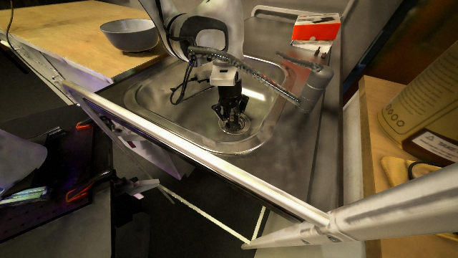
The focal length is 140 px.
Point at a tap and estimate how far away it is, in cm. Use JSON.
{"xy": [317, 89], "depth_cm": 29.6}
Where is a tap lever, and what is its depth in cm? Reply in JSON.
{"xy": [317, 68], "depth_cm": 27.8}
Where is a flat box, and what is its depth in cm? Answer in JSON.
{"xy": [323, 48], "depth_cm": 59.1}
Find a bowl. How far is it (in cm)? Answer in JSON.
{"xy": [121, 34], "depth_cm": 43.3}
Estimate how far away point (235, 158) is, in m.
0.26
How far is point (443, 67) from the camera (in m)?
0.23
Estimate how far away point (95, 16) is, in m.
0.82
